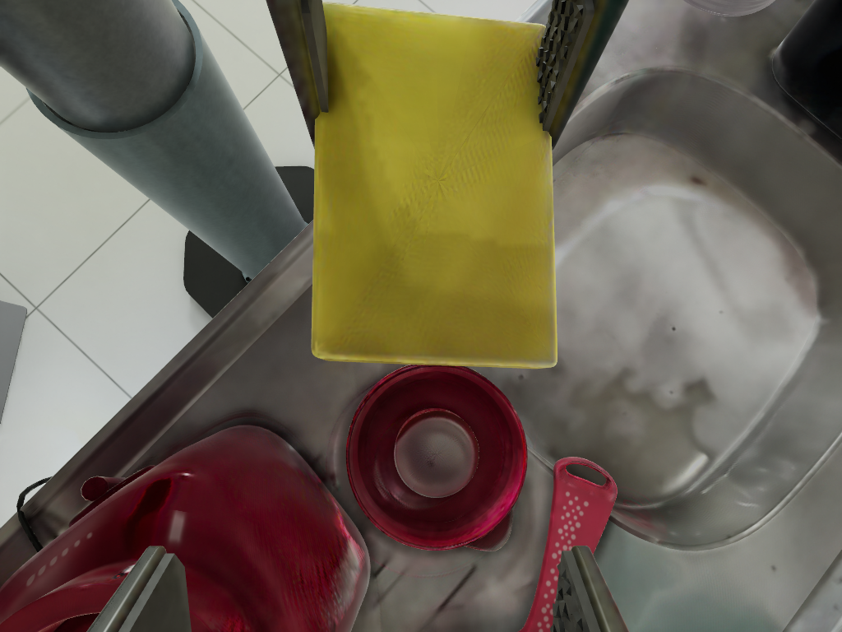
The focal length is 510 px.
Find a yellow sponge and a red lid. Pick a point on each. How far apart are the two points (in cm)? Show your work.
Yellow sponge: at (417, 90), depth ~ 15.4 cm
Red lid: at (461, 435), depth ~ 36.6 cm
Gap in the image plane ~ 15.6 cm
Depth gap = 36.6 - 15.4 = 21.2 cm
Distance = sqrt(gap in the image plane**2 + depth gap**2) = sqrt(15.6**2 + 21.2**2) = 26.3 cm
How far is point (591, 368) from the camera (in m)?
0.504
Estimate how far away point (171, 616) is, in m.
0.109
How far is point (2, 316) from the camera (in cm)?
126.4
